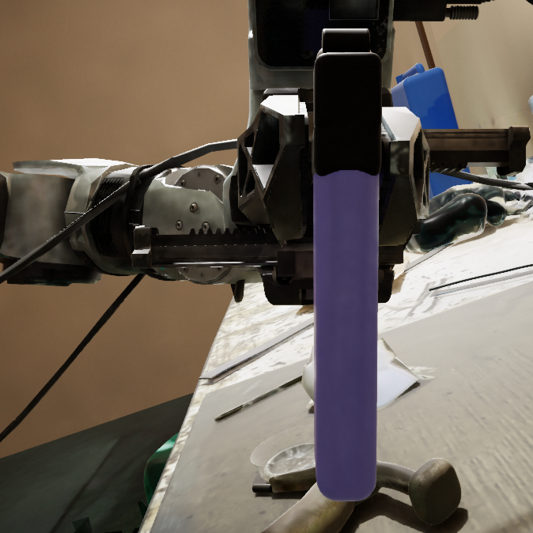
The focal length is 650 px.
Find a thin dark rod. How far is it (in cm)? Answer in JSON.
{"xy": [233, 411], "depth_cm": 58.7}
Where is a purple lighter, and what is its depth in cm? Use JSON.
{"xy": [353, 81], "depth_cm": 10.6}
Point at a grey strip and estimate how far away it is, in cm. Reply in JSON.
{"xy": [255, 351], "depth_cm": 85.8}
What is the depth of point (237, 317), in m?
1.189
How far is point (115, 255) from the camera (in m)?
0.348
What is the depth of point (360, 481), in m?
0.115
